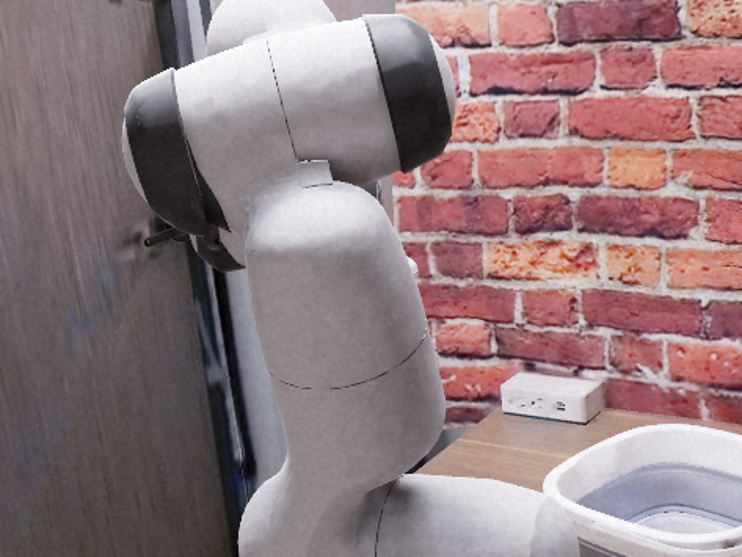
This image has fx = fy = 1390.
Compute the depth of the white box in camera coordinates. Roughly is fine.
2.0 metres
